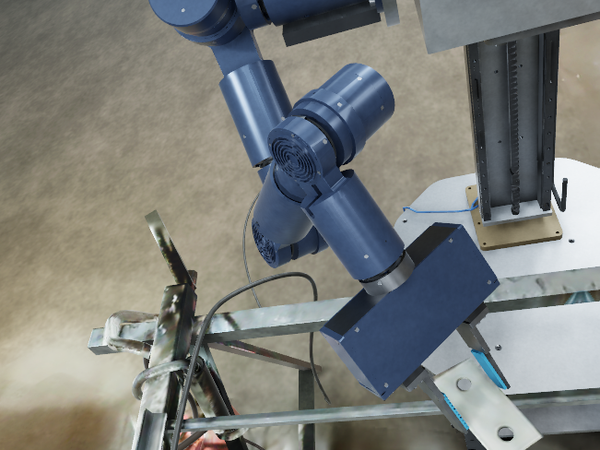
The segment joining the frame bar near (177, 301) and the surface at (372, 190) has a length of 132.8cm.
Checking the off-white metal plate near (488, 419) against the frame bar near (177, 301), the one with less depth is the off-white metal plate.
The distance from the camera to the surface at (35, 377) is 194.7cm.
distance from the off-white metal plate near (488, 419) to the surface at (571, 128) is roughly 168.5cm
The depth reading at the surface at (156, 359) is 78.5cm.
